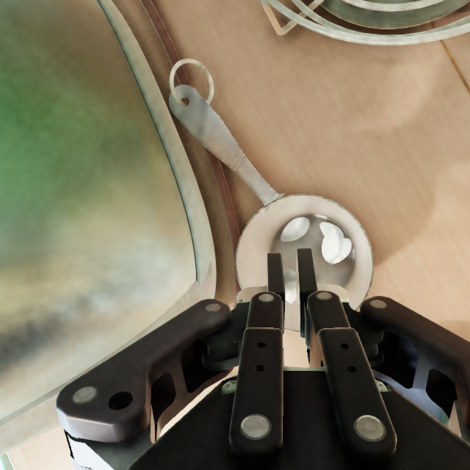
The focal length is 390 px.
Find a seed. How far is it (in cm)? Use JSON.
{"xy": [333, 236], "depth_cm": 21.8}
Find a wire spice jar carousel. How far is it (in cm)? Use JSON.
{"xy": [404, 17], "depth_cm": 20.5}
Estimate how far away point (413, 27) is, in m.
0.210
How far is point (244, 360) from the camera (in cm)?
10.7
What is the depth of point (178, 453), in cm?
8.8
